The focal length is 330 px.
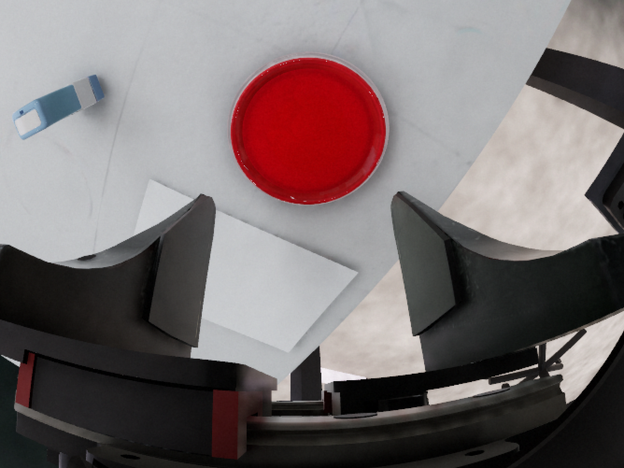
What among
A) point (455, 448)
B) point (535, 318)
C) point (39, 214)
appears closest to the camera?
point (455, 448)

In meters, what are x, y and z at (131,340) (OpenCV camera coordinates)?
(-0.048, 0.030, 0.079)

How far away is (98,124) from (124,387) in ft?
0.604

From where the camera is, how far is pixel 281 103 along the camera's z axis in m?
0.149

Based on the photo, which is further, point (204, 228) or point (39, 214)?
point (39, 214)

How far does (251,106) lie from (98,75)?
94 mm

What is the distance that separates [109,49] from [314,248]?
17.3 centimetres

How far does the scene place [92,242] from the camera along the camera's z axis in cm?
21.1

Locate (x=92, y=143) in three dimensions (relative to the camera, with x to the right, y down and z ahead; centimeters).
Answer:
(-13.4, -5.1, 16.7)

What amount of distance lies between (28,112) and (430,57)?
0.646ft

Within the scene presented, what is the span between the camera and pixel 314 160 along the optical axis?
167mm

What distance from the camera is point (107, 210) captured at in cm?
19.6

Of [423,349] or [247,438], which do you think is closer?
[247,438]

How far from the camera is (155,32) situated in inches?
5.28

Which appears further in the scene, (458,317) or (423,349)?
(423,349)

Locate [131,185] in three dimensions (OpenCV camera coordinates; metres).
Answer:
(-0.112, -0.027, 0.185)

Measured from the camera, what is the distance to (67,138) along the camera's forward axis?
16.4 centimetres

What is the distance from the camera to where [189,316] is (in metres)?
0.118

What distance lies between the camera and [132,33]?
0.133 m

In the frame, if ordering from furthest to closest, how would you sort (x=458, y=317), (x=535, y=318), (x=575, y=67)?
(x=575, y=67) → (x=458, y=317) → (x=535, y=318)

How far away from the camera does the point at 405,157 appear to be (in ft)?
0.597

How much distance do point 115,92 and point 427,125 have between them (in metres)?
0.176

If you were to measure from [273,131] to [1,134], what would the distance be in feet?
0.663
